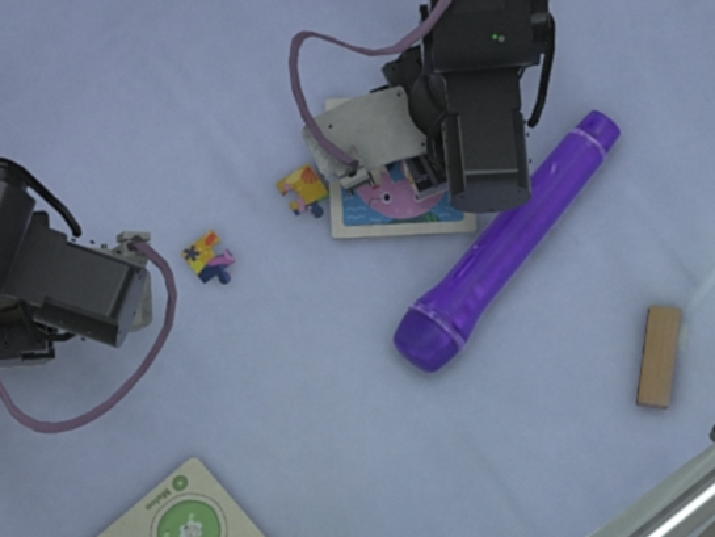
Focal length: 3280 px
the purple toy microphone @ (508, 244) camera distance (centimetres) = 243
the purple toy microphone @ (508, 244) / the jellyfish puzzle board @ (434, 226) distance (centimetres) = 7
the jellyfish puzzle board @ (434, 226) observed depth (centimetres) = 247
est. distance the spot at (408, 256) to the spot at (673, 13) (centimetres) = 28
depth of the spot at (673, 13) (centimetres) = 251
